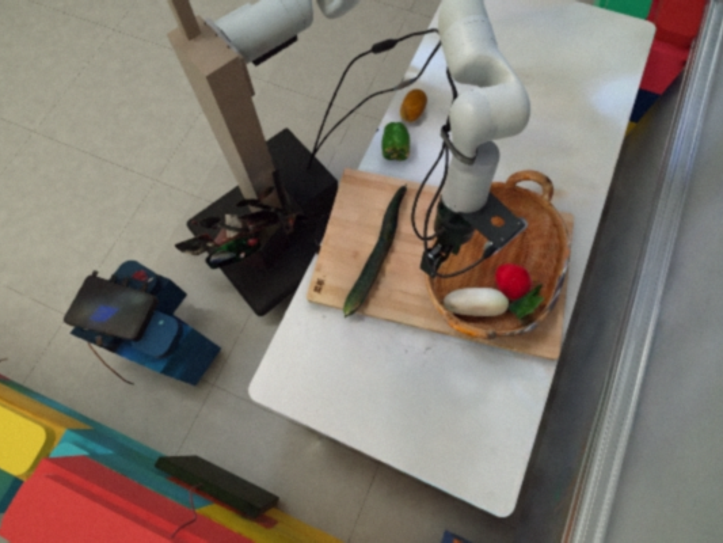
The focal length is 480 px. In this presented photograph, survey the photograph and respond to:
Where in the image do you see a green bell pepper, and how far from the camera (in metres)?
[395, 148], 1.192 metres

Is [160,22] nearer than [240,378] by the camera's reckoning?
No

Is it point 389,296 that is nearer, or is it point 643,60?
point 389,296

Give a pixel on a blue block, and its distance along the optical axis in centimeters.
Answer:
[163,349], 128.5 centimeters

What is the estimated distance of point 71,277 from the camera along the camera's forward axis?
1717 millimetres

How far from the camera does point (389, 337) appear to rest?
3.547 feet

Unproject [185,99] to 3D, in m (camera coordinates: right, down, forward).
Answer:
(-0.744, -0.724, 1.992)

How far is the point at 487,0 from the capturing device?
1432 millimetres

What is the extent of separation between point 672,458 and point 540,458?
0.660m

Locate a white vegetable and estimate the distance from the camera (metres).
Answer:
(474, 306), 1.020 metres

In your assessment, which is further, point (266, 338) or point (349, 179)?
point (266, 338)

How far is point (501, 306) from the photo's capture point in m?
1.020

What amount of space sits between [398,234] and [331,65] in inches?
47.98

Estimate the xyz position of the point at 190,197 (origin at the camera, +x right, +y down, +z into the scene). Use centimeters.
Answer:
(-66.2, -28.6, 182.9)

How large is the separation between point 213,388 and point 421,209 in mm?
932

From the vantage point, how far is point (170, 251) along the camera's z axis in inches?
68.93

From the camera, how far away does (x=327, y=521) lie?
4.728ft

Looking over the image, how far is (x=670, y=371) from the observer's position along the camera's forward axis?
977 mm

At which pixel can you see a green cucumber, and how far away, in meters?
(392, 216), 1.124 meters

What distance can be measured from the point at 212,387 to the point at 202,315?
0.836 ft

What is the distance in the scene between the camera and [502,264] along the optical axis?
43.68 inches

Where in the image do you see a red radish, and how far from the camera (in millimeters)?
[512, 284], 1024 millimeters
